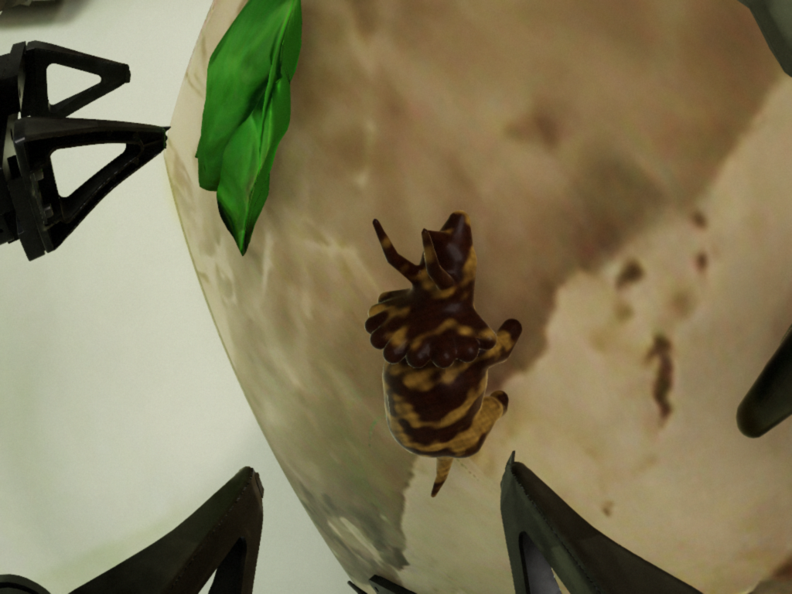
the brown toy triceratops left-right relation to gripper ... right
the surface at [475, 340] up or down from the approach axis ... up
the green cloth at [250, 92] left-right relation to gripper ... left
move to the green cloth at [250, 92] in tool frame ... left by 7.0 cm, then up by 11.6 cm, then forward by 13.2 cm
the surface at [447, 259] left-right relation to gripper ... right
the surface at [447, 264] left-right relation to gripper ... right
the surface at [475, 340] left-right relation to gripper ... right
